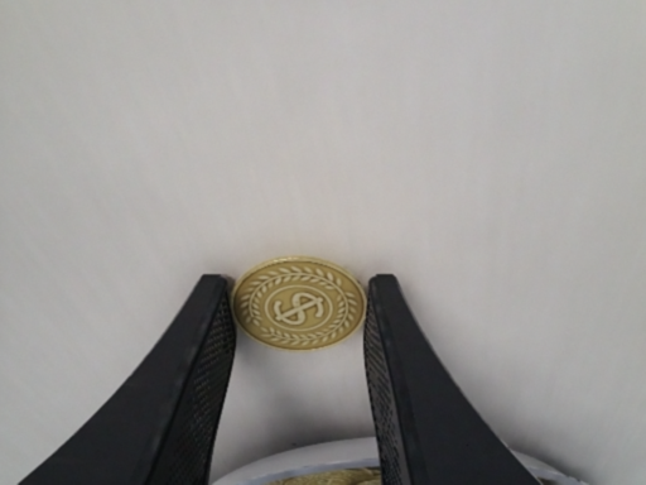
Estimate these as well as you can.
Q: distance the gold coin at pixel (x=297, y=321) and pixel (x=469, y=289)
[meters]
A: 0.045 metres.
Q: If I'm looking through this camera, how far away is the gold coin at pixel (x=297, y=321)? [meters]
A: 0.116 metres.
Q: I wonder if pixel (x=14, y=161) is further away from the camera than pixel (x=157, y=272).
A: No.
